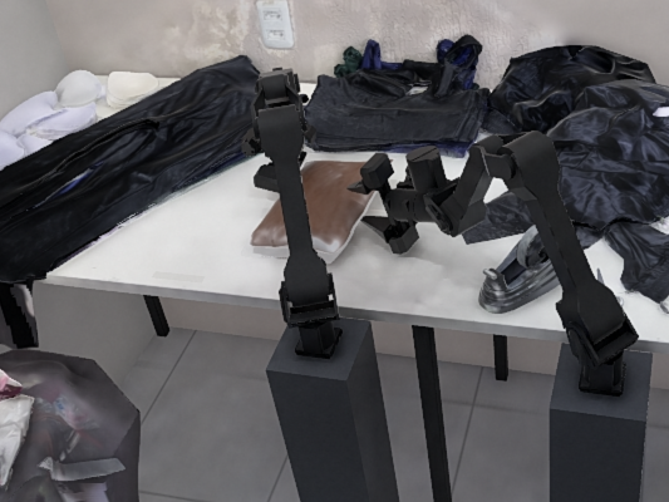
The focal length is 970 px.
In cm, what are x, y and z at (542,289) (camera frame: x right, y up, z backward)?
(35.0, -6.4, -162.5)

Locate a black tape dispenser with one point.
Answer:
(501, 295)

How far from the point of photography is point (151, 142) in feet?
6.773

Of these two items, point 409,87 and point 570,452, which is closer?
point 570,452

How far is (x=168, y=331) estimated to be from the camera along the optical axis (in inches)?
120.18

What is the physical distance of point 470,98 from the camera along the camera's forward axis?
6.663 feet

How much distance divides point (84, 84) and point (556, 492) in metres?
1.482

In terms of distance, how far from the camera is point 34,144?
86.67 inches

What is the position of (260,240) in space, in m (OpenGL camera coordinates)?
(-0.138, 0.020, -1.810)

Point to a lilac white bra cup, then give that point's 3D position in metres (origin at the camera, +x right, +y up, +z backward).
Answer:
(72,116), at (-0.597, 0.307, -2.226)

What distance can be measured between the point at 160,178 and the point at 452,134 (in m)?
0.603

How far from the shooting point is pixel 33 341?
2007 millimetres

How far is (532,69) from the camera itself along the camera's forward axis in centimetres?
202.5

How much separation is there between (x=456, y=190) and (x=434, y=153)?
9.6 centimetres

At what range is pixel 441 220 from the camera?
159.0 centimetres

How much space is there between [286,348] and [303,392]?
79mm

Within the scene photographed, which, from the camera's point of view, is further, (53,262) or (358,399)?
(53,262)

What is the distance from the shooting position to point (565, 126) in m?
1.793

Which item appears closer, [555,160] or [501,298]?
[555,160]
